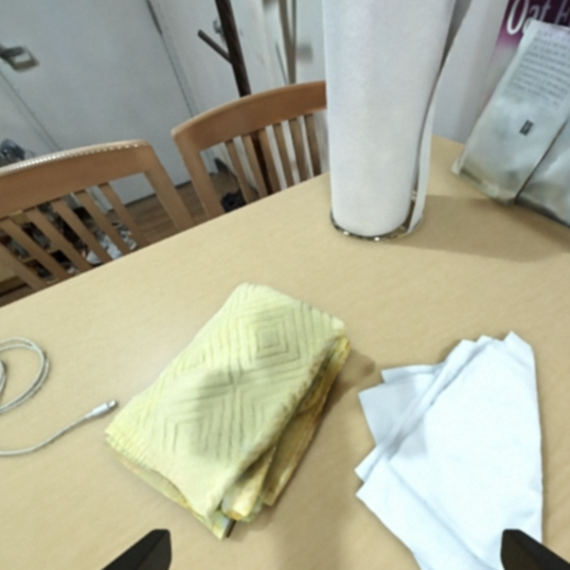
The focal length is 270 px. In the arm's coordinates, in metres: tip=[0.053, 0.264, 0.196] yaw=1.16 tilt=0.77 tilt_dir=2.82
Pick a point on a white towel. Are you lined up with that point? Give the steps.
White towel: at (445, 453)
Spot straight below the gripper: (344, 529)
Offset right in the picture ~ 0.091 m
Offset up in the picture ~ 0.052 m
Picture right, in the arm's axes = (cos(yaw), sin(yaw)) = (cos(1.16), sin(1.16)) = (0.399, 0.917)
Picture up, in the arm's axes = (-sin(yaw), cos(yaw)) = (-0.917, 0.399)
Move = offset right * picture right + offset up * picture up = 0.091 * (0.399, 0.917) + 0.052 * (-0.917, 0.399) = (-0.011, 0.104) m
Goal = tip + move = (0.053, 0.264) + (-0.011, 0.104) = (0.042, 0.368) m
Length of the move = sqrt((-0.011)**2 + 0.104**2) = 0.105 m
Lined up (within 0.02 m)? 0.105 >= 0.02, so no
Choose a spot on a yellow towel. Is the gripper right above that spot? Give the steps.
Yellow towel: at (277, 384)
Spot straight below the gripper: (344, 529)
Offset right in the picture ~ -0.059 m
Offset up in the picture ~ 0.114 m
Picture right, in the arm's axes = (cos(yaw), sin(yaw)) = (cos(1.16), sin(1.16)) = (0.399, 0.917)
Picture up, in the arm's axes = (-sin(yaw), cos(yaw)) = (-0.917, 0.399)
Move = offset right * picture right + offset up * picture up = -0.059 * (0.399, 0.917) + 0.114 * (-0.917, 0.399) = (-0.128, -0.009) m
Goal = tip + move = (0.053, 0.264) + (-0.128, -0.009) = (-0.075, 0.255) m
Length of the move = sqrt((-0.128)**2 + (-0.009)**2) = 0.128 m
Lined up (within 0.02 m)? 0.128 >= 0.02, so no
